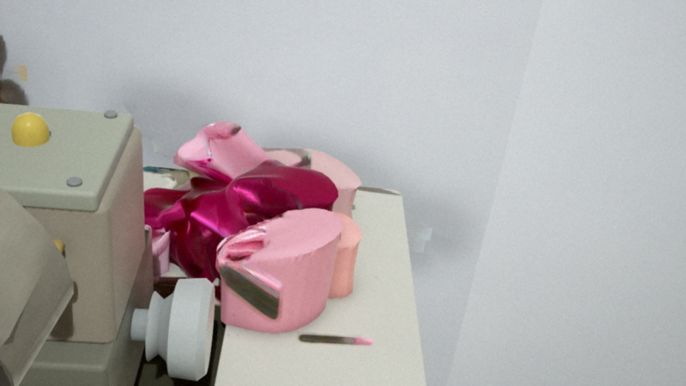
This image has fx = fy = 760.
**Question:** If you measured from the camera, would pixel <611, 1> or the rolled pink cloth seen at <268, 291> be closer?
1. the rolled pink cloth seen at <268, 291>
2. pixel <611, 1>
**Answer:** 1. the rolled pink cloth seen at <268, 291>

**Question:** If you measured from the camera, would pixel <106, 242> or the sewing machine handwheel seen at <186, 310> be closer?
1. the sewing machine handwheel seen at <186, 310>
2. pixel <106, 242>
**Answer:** 2. pixel <106, 242>

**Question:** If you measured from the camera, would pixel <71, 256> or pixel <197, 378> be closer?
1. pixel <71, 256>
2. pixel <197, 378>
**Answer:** 1. pixel <71, 256>

